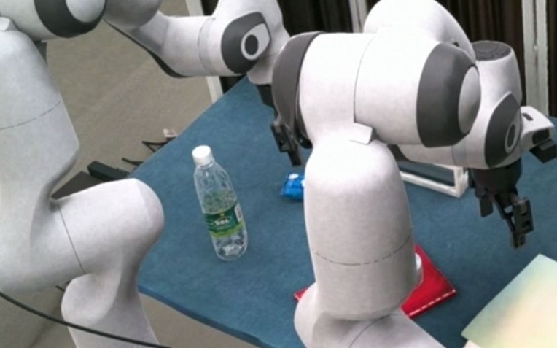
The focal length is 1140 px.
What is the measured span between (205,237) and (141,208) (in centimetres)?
50.5

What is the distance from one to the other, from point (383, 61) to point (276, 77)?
0.118 meters

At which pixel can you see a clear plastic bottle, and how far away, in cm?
(230, 224), 193.1 cm

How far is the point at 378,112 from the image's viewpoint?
43.94 inches

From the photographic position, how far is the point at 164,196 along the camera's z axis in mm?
2158

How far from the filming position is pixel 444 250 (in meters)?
1.897

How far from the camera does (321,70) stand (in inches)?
44.82

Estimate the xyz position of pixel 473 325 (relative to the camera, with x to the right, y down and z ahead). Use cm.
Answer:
(30.0, 23.4, 173.5)

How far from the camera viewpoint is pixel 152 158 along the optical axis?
2.257 metres

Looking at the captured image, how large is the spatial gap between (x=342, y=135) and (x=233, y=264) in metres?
0.874

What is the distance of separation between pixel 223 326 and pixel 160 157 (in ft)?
1.614

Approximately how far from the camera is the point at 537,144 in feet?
5.357

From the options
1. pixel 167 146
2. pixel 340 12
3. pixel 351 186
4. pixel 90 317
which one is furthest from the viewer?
pixel 340 12

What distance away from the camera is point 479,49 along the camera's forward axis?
1534 millimetres

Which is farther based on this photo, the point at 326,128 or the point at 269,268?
the point at 269,268

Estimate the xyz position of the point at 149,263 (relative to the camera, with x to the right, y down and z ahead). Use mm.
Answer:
(-227, 157, 2021)

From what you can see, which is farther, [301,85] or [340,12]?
[340,12]

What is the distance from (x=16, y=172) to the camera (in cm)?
147.9
